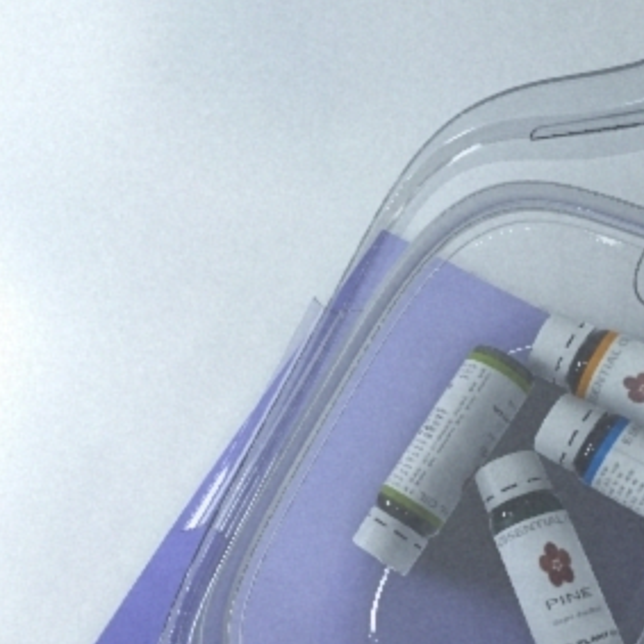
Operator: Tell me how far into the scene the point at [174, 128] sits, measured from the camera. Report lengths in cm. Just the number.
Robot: 37.4
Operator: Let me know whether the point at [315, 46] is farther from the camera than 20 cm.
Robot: Yes
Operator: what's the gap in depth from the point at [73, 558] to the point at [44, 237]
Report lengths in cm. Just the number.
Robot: 7.1
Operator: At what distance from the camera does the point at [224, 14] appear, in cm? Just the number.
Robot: 39.0
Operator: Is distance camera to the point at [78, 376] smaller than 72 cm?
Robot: Yes
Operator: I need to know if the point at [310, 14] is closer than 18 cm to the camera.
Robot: No
